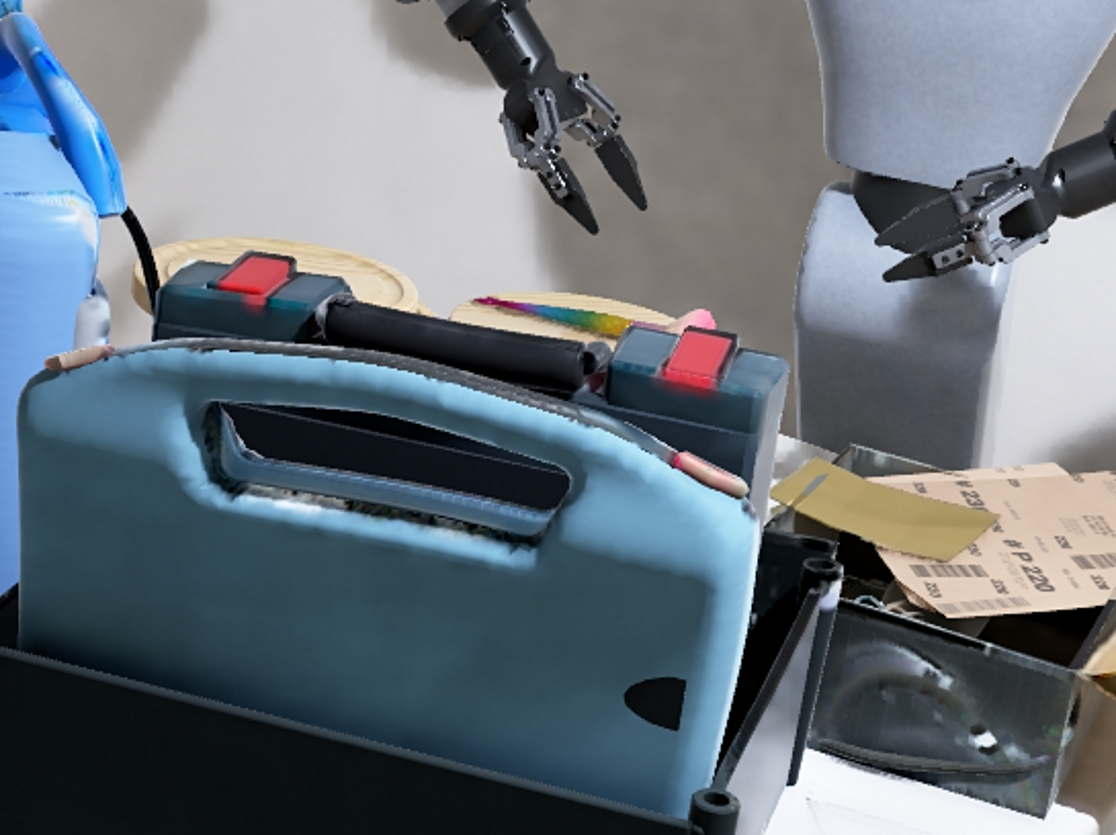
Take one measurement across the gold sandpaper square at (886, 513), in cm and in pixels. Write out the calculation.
Physical size ≈ 13.0 cm
Endpoints: (782, 481), (974, 541)
Size in pixels = √((974 − 782)² + (541 − 481)²) = 201 px
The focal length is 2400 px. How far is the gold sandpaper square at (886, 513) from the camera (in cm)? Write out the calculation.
Distance from the camera = focal length × physical size ÷ size in pixels = 2400 × 13.0 ÷ 201 = 155.2 cm
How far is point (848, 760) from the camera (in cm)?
140.6
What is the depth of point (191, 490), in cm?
107.3
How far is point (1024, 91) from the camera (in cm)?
185.5
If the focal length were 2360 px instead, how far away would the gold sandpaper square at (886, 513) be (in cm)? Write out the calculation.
Distance from the camera = focal length × physical size ÷ size in pixels = 2360 × 13.0 ÷ 201 = 152.6 cm
